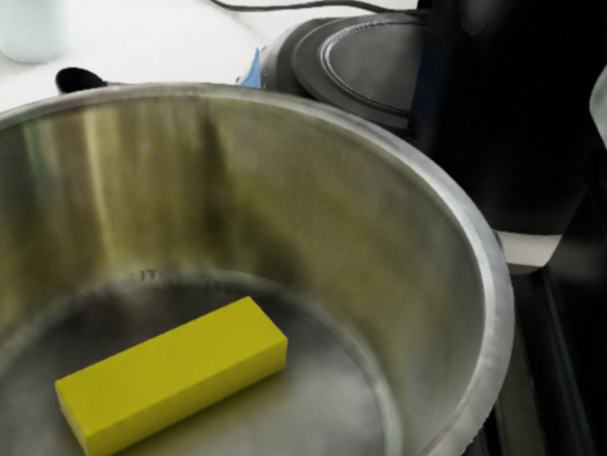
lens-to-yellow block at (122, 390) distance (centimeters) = 24
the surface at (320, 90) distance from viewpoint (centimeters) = 44
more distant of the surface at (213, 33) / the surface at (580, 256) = surface at (213, 33)
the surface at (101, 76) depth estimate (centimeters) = 55
